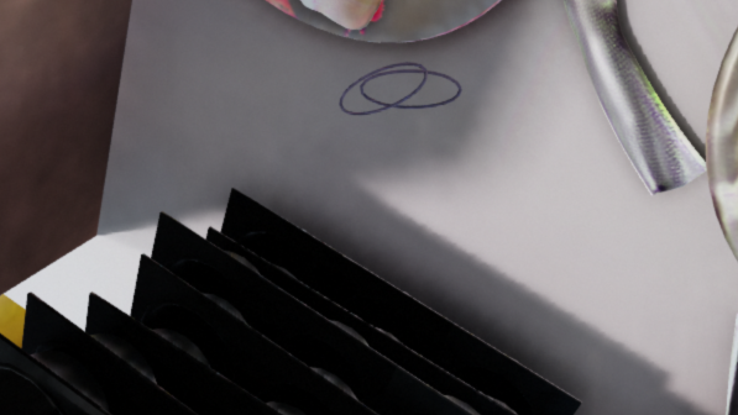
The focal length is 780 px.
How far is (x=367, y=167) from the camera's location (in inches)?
19.17

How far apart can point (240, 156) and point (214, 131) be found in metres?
0.025

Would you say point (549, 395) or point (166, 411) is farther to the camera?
point (549, 395)

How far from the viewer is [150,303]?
0.464 m

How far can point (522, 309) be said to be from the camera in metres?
0.480

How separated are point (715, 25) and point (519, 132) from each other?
4.54 inches

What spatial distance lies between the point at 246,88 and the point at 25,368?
21.0 cm

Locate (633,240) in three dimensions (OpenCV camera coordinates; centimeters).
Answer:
(14.5, 1.8, 42.5)

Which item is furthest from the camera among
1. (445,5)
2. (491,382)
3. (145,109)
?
(145,109)

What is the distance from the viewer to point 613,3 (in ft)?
1.201

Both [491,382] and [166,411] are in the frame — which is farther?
[491,382]

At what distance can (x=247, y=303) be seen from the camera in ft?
1.528

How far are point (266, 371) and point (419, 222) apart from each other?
12.8 centimetres

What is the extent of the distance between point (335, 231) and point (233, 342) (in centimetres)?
11.1

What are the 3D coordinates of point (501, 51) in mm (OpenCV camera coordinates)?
(71, -84, 412)

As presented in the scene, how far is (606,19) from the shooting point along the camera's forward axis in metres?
0.369

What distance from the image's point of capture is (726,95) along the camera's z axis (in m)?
0.291

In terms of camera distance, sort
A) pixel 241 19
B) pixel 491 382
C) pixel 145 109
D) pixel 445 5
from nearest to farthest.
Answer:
pixel 445 5, pixel 241 19, pixel 491 382, pixel 145 109

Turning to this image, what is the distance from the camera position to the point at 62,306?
2.326ft

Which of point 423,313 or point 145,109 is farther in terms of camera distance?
point 145,109

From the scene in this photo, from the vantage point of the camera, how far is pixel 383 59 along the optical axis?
1.469 feet

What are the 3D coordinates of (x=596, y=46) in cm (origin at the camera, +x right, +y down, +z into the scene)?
(11.2, -7.9, 37.6)

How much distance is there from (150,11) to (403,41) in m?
0.192
